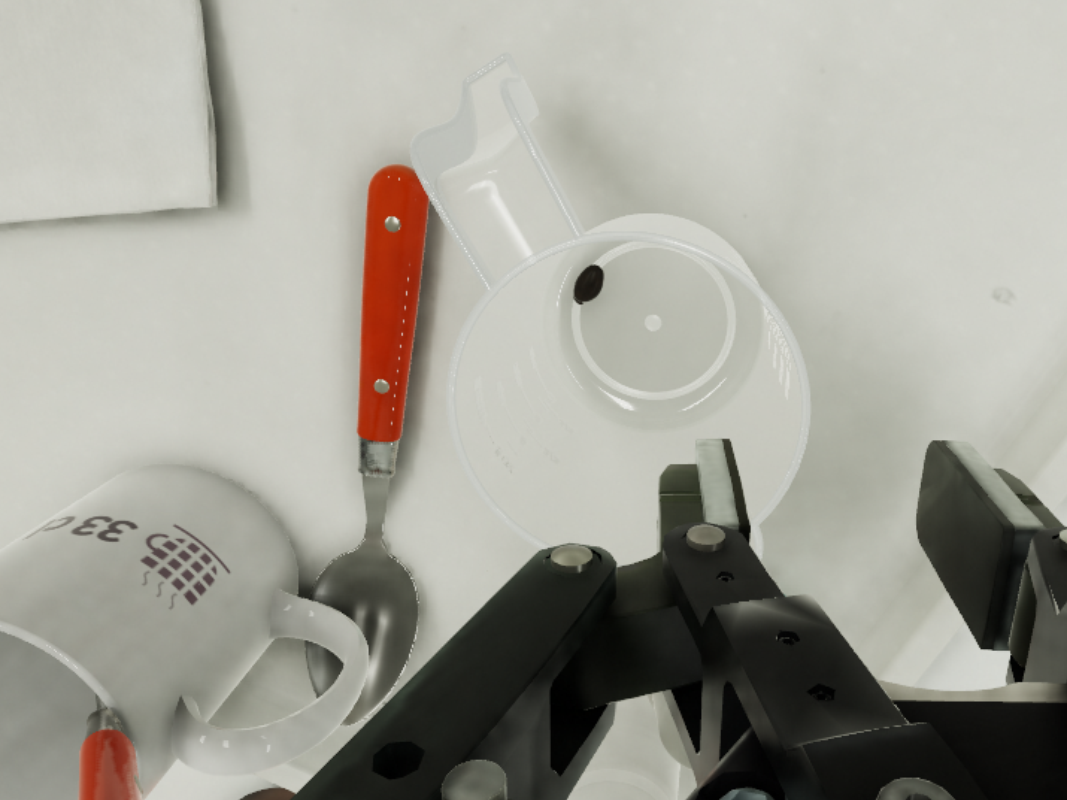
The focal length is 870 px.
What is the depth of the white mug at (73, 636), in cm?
24.6
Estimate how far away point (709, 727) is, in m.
0.10
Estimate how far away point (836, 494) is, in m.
0.29
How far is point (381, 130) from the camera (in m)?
0.26
